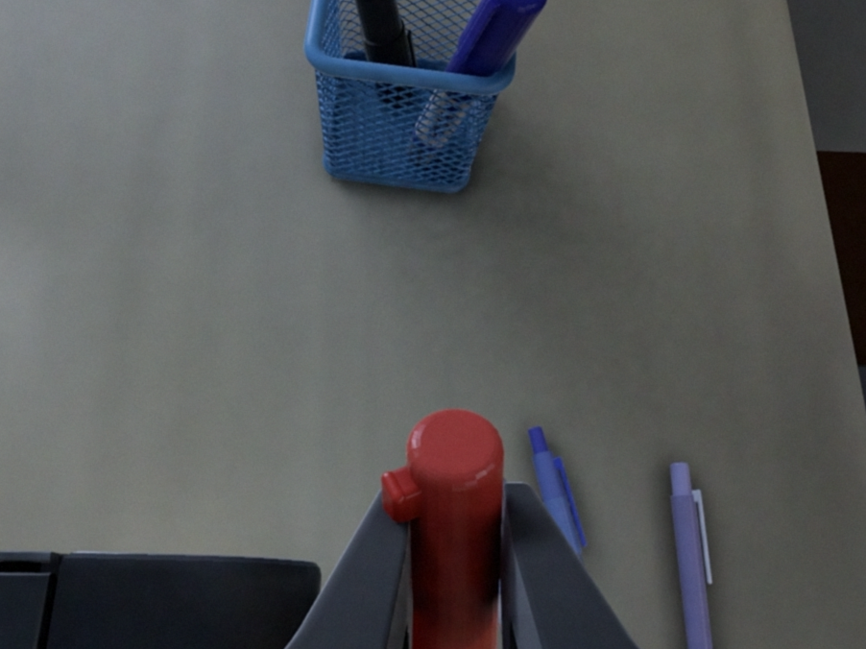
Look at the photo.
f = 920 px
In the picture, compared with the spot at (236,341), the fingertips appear lower.
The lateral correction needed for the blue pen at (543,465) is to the right.
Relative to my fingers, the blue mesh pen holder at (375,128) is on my left.
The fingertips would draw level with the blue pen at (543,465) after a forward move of 20.3 cm.
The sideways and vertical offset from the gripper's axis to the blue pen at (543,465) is 4.2 cm right and 17.9 cm down.
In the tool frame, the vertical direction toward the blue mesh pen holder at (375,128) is down.
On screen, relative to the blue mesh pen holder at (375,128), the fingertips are lower.
